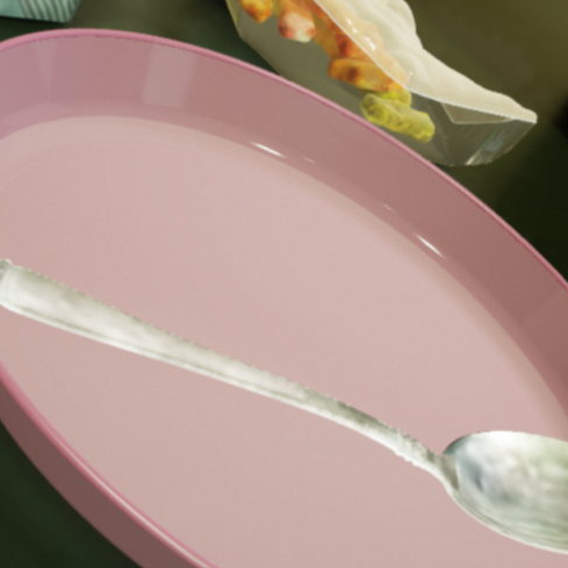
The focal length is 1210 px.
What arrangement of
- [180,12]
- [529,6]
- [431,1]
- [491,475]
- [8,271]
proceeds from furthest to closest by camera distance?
1. [529,6]
2. [431,1]
3. [180,12]
4. [491,475]
5. [8,271]

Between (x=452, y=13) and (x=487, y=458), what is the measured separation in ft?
1.06

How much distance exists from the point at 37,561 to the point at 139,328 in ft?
0.20

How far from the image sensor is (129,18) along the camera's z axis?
14.40 inches

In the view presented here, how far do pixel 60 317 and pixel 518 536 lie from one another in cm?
10.5

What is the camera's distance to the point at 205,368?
242 millimetres

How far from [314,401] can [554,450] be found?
2.55 inches

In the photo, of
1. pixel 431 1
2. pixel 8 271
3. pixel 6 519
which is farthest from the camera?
pixel 431 1

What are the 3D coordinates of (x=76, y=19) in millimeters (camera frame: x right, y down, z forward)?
(-59, -76, 346)

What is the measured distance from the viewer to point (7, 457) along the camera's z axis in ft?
0.68

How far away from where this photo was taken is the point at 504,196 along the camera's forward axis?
0.42 metres

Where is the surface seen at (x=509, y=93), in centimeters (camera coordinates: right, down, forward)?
(9.4, -7.9, 50.6)

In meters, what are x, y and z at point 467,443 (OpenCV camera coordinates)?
(0.041, 0.036, 0.272)

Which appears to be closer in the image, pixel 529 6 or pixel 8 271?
pixel 8 271

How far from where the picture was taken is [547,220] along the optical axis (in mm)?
422

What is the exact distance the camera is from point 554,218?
1.398ft

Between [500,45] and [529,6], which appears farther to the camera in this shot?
[529,6]

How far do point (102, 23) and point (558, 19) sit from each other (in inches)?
14.22

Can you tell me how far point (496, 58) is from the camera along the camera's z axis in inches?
21.03

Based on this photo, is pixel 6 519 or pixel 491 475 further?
pixel 491 475

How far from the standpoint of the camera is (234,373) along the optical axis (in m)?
0.24

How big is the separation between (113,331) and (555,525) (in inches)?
4.22

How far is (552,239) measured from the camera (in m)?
0.41
